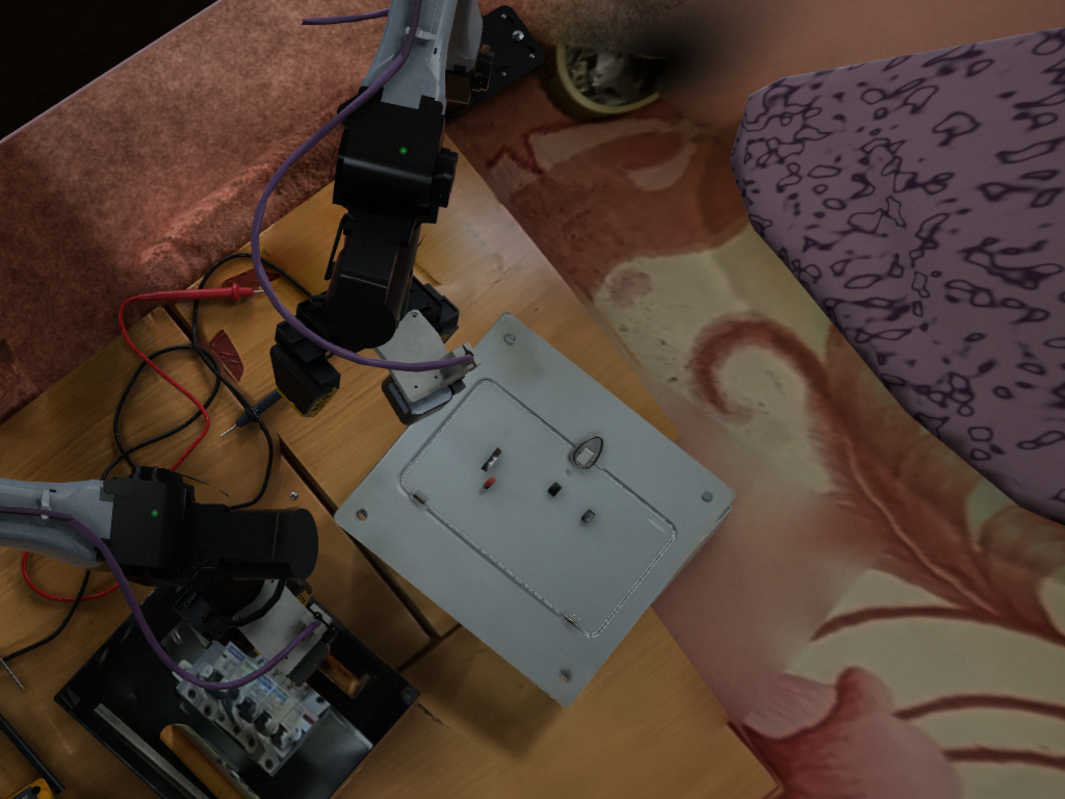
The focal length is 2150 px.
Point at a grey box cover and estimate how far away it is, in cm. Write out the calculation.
Position in the image: (498, 568)
Edges: (449, 613), (619, 400)
Span in the image = sqrt((619 - 449)^2 + (613 - 400)^2) = 273 px
Real span: about 24.3 cm
Depth = focal length * real span / span in the image = 2150 * 24.3 / 273 = 191.4 cm
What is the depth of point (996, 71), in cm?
201.9
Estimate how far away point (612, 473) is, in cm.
190.3
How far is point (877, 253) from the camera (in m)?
1.967
